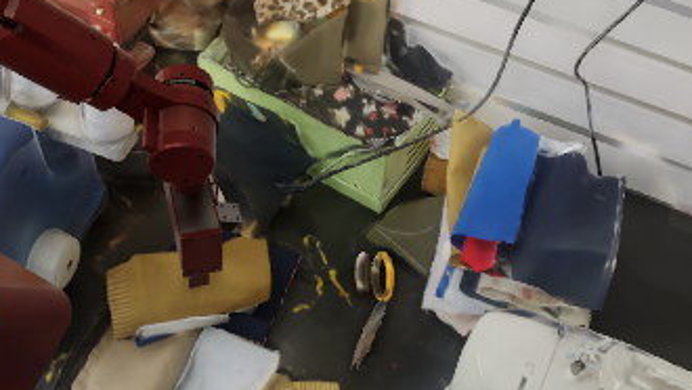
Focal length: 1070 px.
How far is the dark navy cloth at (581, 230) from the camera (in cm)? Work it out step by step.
True span: about 11.6 cm
Edges: (522, 211), (618, 243)
Apparent span = sqrt((618 - 522)^2 + (243 - 211)^2) = 101 px
Depth = focal length * true span / apparent span = 1070 * 11.6 / 101 = 122.9 cm
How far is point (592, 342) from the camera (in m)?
0.995
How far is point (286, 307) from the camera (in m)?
1.311
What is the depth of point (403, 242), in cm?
138.0
